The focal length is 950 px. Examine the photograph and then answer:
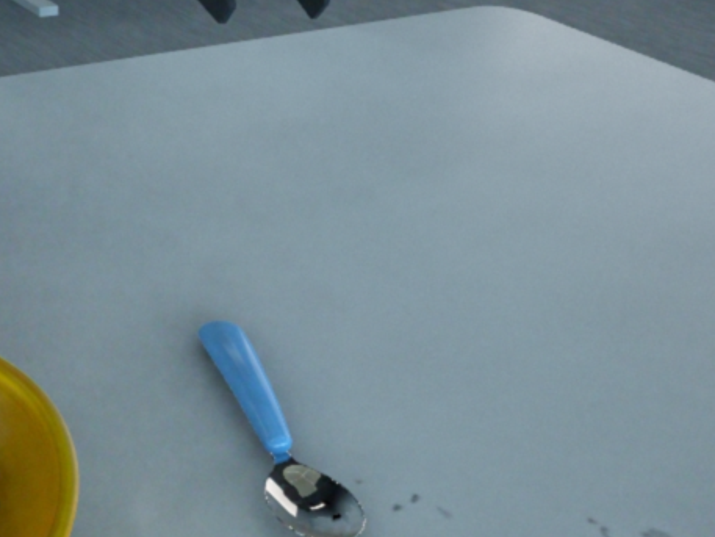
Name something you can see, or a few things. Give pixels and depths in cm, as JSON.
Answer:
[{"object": "spoon", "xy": [285, 487], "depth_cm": 33.2}]

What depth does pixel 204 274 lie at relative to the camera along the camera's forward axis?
0.444 meters

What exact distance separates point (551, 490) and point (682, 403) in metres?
0.094

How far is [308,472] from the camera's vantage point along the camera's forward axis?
0.339 metres

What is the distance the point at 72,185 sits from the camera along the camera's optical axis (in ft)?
1.634

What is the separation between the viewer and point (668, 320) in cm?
47.4

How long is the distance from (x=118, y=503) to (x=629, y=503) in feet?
0.609

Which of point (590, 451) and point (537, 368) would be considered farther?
point (537, 368)

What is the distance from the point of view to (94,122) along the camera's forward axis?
56.9 centimetres

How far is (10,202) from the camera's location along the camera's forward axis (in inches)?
18.62

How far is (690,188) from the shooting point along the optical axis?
0.616 m

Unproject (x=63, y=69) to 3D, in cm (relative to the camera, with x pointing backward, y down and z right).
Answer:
(-63.4, -13.6, -20.1)

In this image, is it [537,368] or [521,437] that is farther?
[537,368]

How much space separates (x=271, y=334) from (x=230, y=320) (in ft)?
0.065

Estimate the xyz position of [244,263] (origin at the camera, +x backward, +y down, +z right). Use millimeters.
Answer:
(-458, -2, -55)

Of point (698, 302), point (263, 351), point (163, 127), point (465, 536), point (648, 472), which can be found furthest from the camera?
point (163, 127)

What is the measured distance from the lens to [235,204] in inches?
19.99
